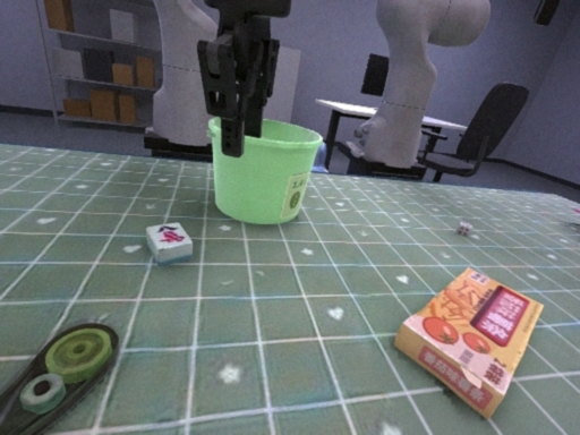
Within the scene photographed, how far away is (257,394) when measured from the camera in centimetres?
18.3

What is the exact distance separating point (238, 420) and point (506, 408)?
0.184m

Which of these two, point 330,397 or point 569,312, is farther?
point 569,312

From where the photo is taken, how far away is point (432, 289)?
12.37 inches

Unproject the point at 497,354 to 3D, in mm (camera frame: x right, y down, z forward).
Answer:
(151, 99, 212)

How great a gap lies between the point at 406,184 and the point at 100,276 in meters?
0.610

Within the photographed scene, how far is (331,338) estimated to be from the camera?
233 mm

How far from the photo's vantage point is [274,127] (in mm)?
450

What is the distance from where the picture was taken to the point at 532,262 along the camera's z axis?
41.2 cm

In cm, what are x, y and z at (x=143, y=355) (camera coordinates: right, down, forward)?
(-9.8, 9.1, 19.4)

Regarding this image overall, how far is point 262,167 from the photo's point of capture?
337 millimetres

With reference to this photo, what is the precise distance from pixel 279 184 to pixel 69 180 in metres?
0.300

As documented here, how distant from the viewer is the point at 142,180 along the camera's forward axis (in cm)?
44.7

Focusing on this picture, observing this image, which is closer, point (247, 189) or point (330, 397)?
point (330, 397)

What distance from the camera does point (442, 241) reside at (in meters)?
0.424

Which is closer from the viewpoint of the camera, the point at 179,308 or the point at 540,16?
the point at 179,308

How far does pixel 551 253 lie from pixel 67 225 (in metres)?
0.656

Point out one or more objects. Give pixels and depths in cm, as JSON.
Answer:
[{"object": "white mahjong tile", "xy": [171, 248], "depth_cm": 27.3}, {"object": "correction tape dispenser", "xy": [35, 404], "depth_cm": 14.6}, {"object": "green bucket", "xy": [276, 168], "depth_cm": 34.1}]
